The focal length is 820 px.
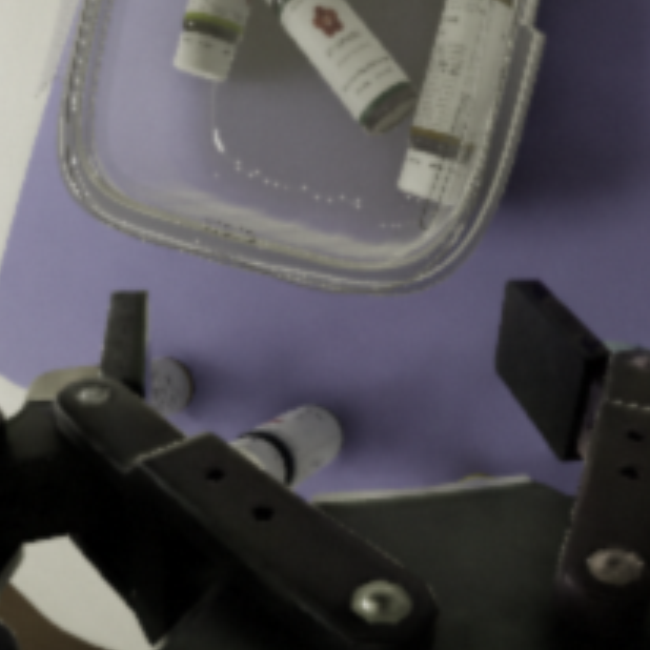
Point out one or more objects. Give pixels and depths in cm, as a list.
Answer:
- bottle (301, 430): 27.3 cm

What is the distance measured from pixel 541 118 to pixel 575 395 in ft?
0.554

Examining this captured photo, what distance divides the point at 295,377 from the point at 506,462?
0.283 ft

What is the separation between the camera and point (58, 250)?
345mm

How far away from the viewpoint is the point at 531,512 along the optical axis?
10.2cm

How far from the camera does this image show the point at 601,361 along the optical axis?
0.140m

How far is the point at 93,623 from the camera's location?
0.353 meters

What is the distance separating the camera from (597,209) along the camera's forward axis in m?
0.281

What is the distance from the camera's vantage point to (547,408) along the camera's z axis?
0.154 metres

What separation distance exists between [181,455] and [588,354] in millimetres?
77

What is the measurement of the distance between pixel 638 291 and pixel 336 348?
11.3 cm

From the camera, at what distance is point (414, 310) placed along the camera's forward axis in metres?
0.302

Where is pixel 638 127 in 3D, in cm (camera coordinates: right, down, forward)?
(11.3, -6.5, 27.4)

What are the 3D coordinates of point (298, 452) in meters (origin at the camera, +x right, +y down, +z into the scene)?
(-0.008, 0.041, 0.260)

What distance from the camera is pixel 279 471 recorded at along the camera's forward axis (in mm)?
246
